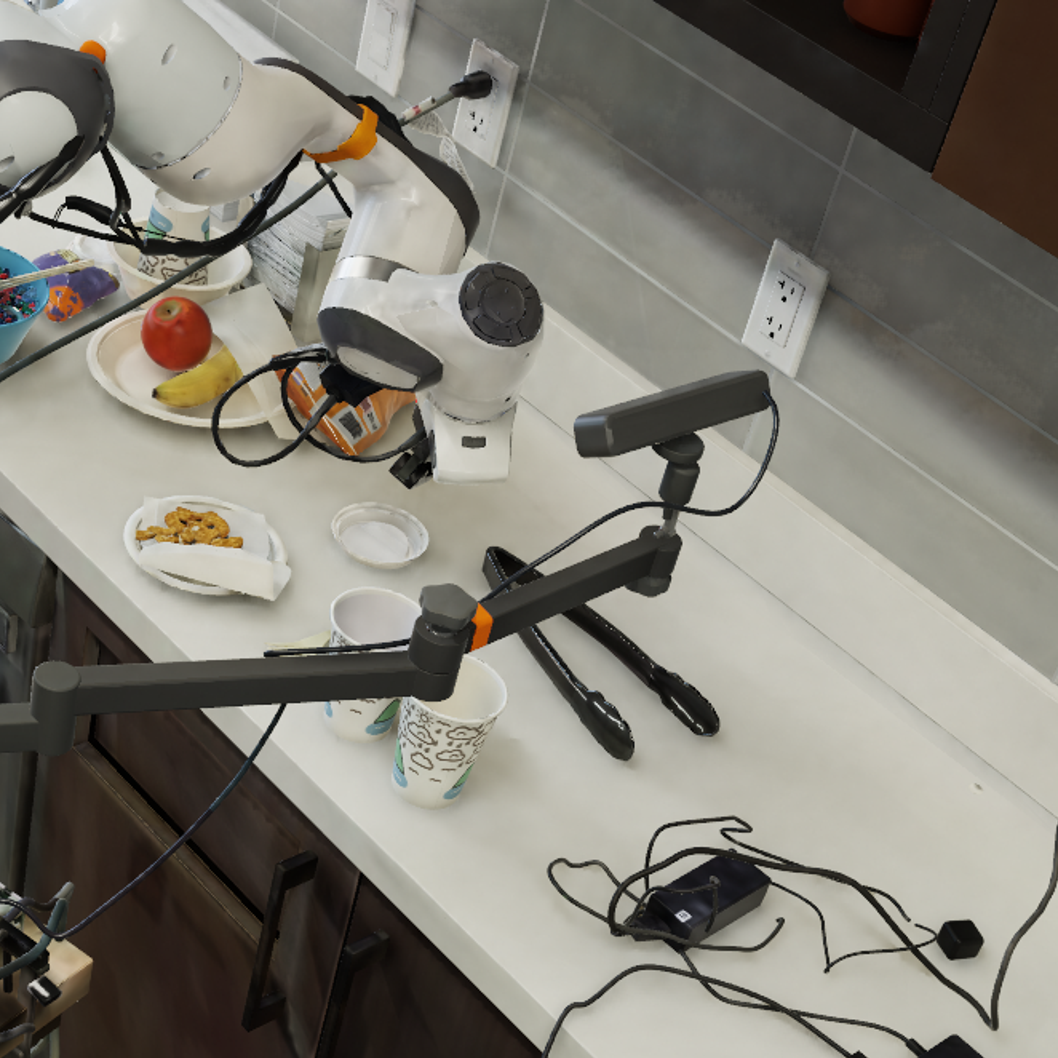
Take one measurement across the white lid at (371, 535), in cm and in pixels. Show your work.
Actual size ≈ 9.3 cm
Endpoints: (334, 535), (428, 535)
Apparent size = 428 - 334 = 94 px
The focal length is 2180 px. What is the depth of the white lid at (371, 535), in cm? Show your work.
Depth = focal length × actual size / apparent size = 2180 × 9.3 / 94 = 215.7 cm
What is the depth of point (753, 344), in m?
2.118
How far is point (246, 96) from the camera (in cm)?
154.8
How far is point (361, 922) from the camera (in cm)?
188.7
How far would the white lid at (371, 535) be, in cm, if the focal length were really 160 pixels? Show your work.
Depth = focal length × actual size / apparent size = 160 × 9.3 / 94 = 15.8 cm
